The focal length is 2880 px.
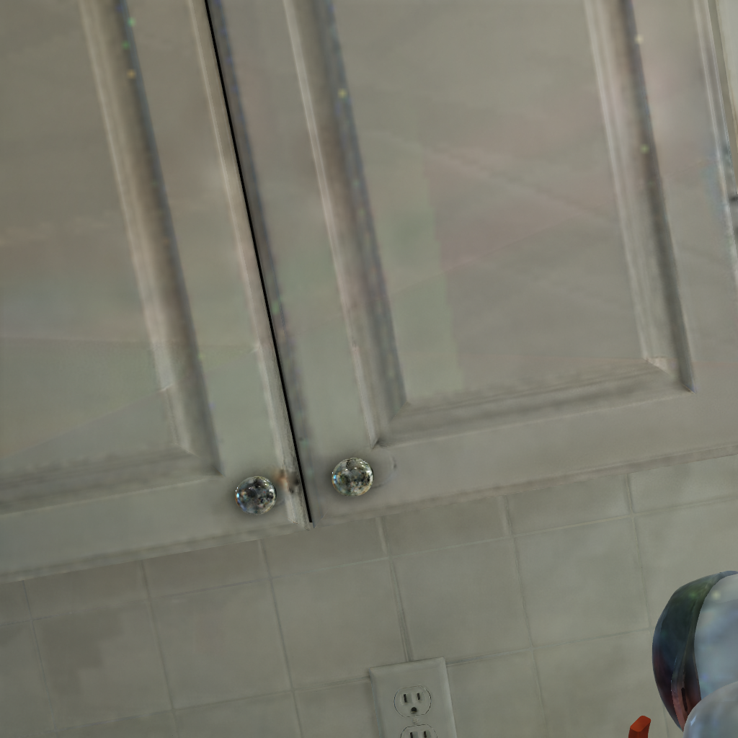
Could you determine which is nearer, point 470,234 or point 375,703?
point 470,234

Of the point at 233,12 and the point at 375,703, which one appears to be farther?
the point at 375,703

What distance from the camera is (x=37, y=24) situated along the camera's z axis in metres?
2.198

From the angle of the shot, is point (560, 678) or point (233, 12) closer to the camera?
point (233, 12)

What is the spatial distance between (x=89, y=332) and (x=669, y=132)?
0.478 meters

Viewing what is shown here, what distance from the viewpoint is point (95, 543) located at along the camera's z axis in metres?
2.306

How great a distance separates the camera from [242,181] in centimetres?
225.0

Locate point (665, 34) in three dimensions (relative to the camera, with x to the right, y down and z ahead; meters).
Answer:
(0.226, -0.256, 2.201)

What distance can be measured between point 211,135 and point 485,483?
0.353m

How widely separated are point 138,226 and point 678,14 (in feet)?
1.468

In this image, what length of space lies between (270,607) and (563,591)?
0.270 m

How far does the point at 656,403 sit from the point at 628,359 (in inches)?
1.67

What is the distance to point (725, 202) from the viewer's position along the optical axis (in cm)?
223.6

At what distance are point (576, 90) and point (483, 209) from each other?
4.59 inches

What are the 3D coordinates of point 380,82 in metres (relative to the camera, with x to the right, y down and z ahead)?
(0.009, -0.220, 2.210)

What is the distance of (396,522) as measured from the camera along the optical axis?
2.633 meters

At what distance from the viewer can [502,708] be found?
2.681 meters

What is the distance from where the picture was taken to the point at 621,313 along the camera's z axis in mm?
2258

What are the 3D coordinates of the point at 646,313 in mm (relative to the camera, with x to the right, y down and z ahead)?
(218, -44, 2262)

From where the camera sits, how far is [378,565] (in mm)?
2643

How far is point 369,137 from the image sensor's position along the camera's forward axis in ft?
7.288
